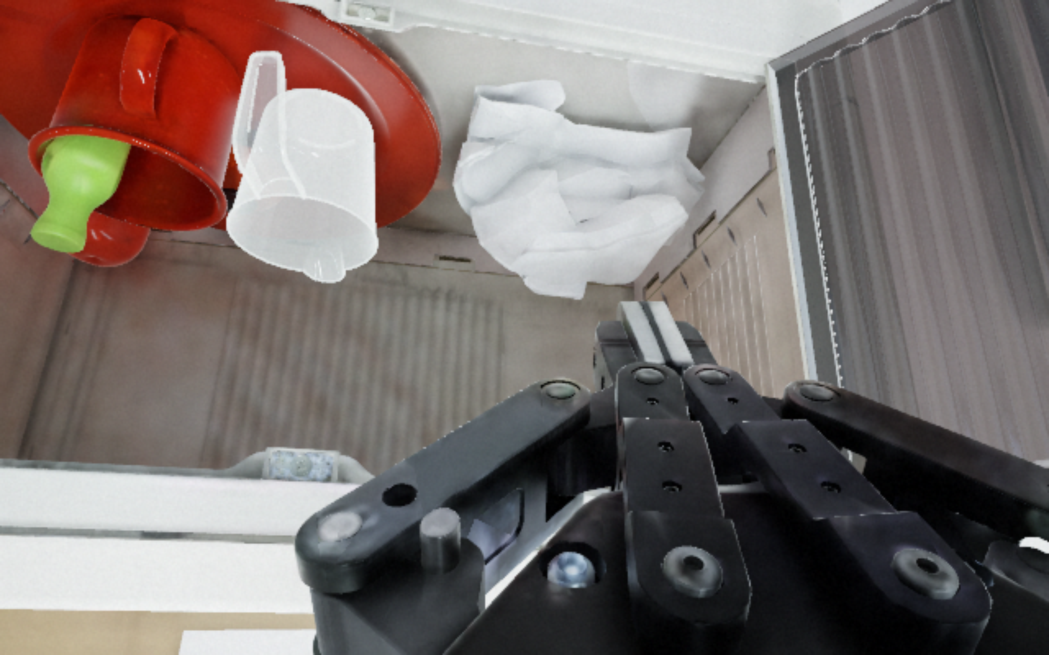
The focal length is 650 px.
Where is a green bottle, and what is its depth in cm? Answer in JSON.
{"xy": [77, 194], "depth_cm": 31.1}
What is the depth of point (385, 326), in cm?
52.7
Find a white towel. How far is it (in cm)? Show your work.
Location: (548, 226)
Edge pixels: (459, 156), (678, 233)
Apparent size = √((678 - 459)² + (233 - 156)²) = 232 px
True size ≈ 13.6 cm
Distance from the camera = focal length × true size / apparent size = 650 × 13.6 / 232 = 38.1 cm
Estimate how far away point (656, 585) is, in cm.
6.9
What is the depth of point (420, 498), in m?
0.092
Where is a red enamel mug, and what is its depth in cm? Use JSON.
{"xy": [168, 100], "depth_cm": 31.9}
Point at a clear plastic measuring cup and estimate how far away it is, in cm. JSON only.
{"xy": [302, 169], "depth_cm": 34.6}
